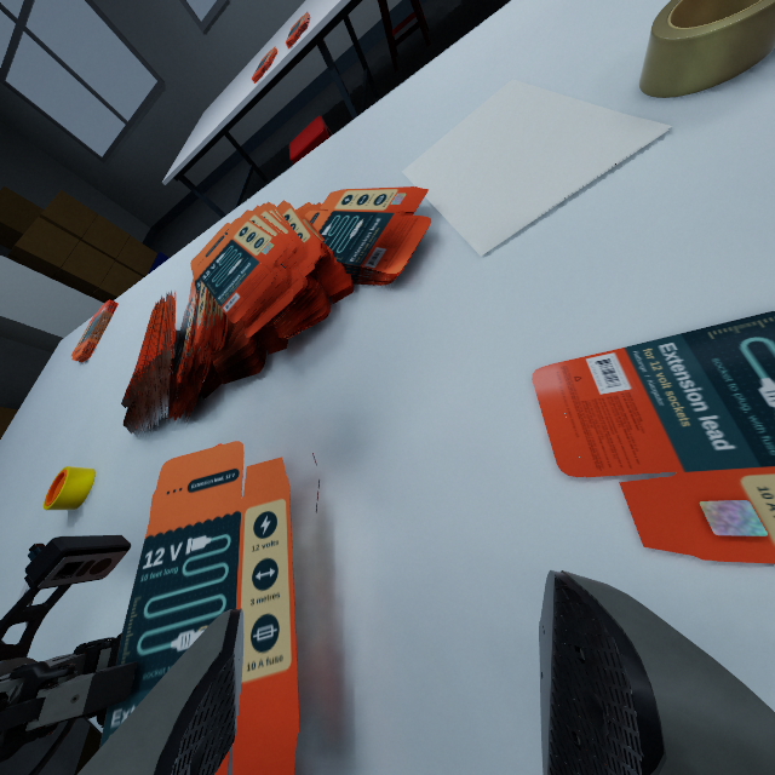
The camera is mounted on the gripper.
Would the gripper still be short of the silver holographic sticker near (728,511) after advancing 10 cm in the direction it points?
nope
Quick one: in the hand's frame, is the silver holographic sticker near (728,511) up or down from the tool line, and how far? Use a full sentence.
For the arm to point straight at the silver holographic sticker near (728,511), its up/down shift in the end effector's frame is 0.5 in down.
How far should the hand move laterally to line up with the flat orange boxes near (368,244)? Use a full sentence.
Taken left-right from the claw, the flat orange boxes near (368,244) is located 1.2 in to the left.
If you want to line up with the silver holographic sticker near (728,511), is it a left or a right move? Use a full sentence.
With respect to the fingers, the silver holographic sticker near (728,511) is located on the right.
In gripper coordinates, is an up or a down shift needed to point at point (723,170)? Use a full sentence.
In the gripper's frame, pointing straight at point (723,170) requires the gripper to move up.
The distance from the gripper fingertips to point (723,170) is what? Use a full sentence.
Measured from the fingertips, point (723,170) is 16.8 in away.
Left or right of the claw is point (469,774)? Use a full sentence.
To center on point (469,774), the arm must translate right.
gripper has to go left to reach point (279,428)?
yep
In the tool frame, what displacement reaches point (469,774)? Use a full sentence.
In the gripper's own frame, the offset from the fingertips to point (469,774) is 2.1 in to the right, 7.7 in down and 3.3 in forward.
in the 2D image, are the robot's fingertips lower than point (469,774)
Nope.
